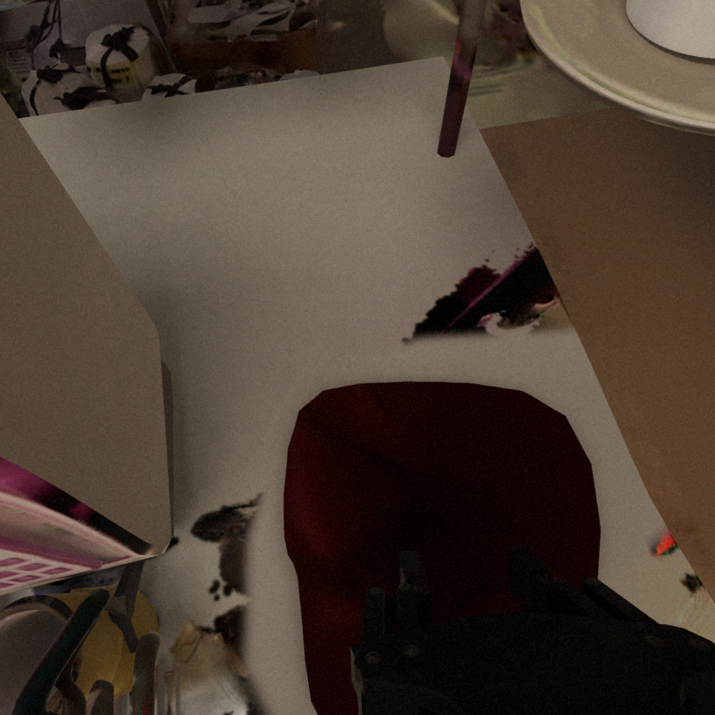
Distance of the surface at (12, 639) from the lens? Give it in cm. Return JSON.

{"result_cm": 19.9}

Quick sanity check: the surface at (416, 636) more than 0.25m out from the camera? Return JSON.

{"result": false}

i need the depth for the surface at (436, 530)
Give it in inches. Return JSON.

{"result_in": 9.9}

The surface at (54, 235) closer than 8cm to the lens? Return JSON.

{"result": false}

